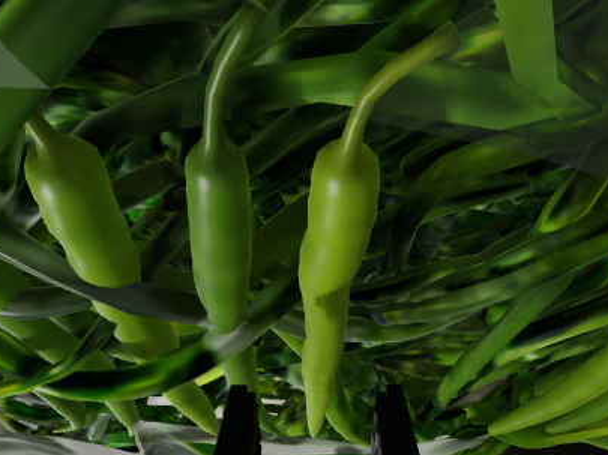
**What move in the plane normal to the approach direction makes the tool tip face the long green pepper @ (96, 250) head-on? No need to be exact.**
Slide 2 inches to the left and 2 inches up.

**does the gripper's pointing line pass within 1 inch of the surface at (442, 308)
True or false?**
false

